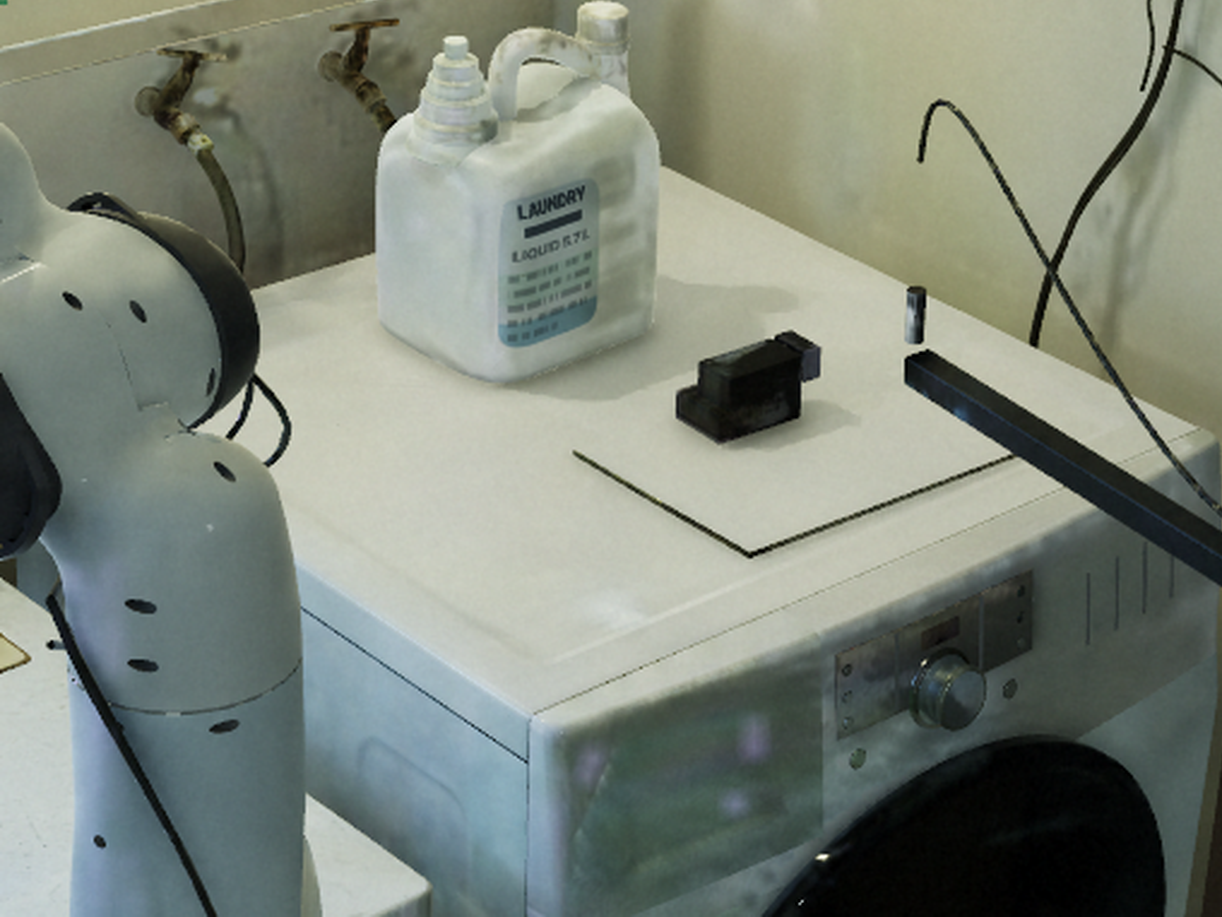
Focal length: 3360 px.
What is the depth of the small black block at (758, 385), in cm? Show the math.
True size ~ 11.8 cm
Endpoints: (676, 414), (820, 365)
Size in the image = sqrt((820 - 676)**2 + (414 - 365)**2) = 152 px
Depth = focal length * true size / size in the image = 3360 * 11.8 / 152 = 260.8 cm
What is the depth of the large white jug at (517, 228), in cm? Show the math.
True size ~ 27.4 cm
Endpoints: (517, 31), (517, 382)
Size in the image = 382 - 31 = 351 px
Depth = focal length * true size / size in the image = 3360 * 27.4 / 351 = 262.3 cm
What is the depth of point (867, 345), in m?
2.753
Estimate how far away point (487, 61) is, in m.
3.222
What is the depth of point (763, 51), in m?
3.072
